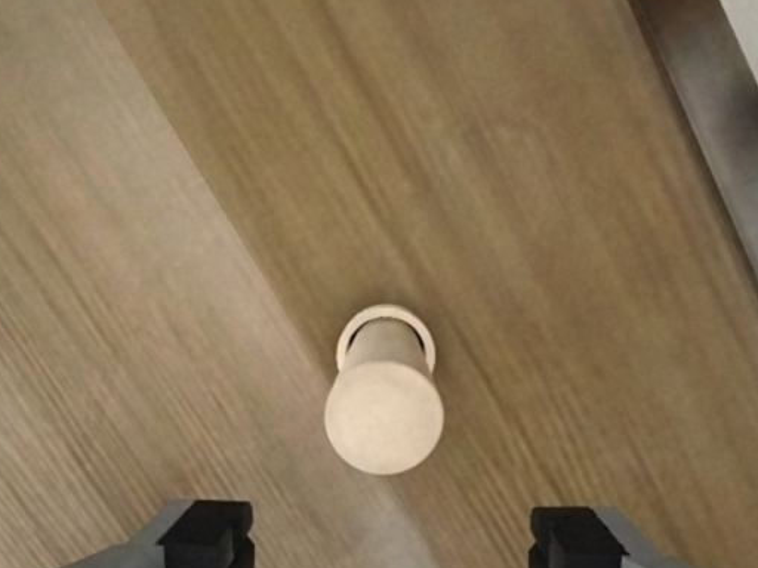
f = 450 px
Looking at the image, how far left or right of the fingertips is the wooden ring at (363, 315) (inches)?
From here, 0.5 inches left.

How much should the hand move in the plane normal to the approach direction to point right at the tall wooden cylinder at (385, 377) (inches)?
Move 0.1 inches left and 1.0 inches up.

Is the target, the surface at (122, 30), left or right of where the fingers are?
For the surface at (122, 30), it's left.

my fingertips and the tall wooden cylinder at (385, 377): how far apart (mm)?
35 millimeters from the fingertips.

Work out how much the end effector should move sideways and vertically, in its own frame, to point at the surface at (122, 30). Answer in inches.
It's 4.2 inches left and 5.7 inches up.

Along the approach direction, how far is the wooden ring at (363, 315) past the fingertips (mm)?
Around 97 millimeters forward.

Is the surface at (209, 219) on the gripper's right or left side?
The answer is left.

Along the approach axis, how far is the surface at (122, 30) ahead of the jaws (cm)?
10.7 centimeters forward.

